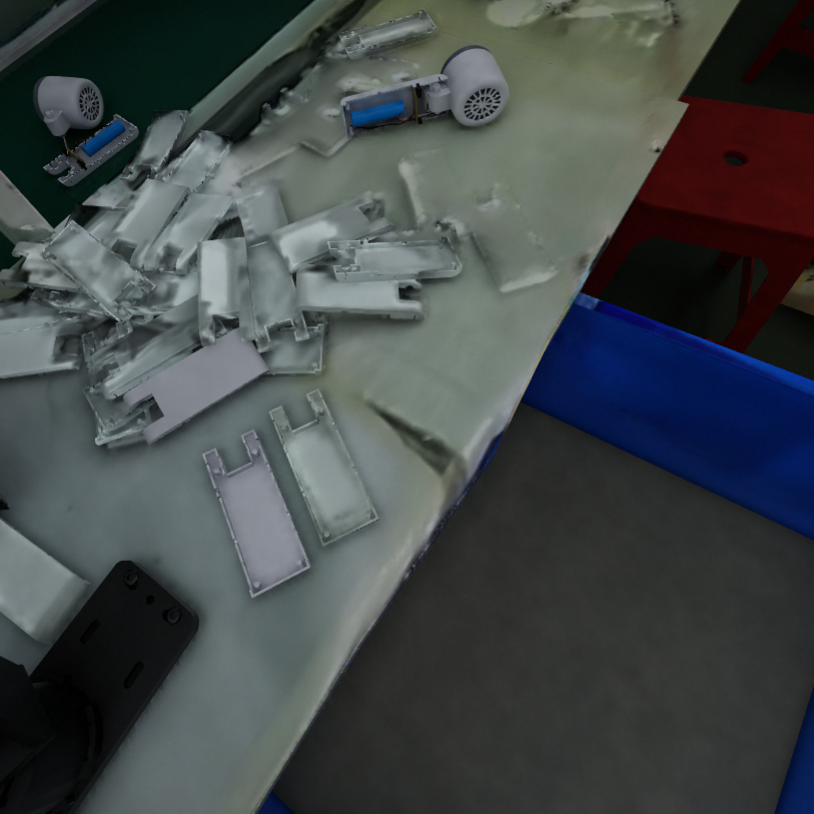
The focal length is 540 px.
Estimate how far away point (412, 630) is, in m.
0.570
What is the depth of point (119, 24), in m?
0.746
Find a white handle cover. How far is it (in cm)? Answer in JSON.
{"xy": [269, 567], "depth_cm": 36.1}
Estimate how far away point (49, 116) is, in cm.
59.5
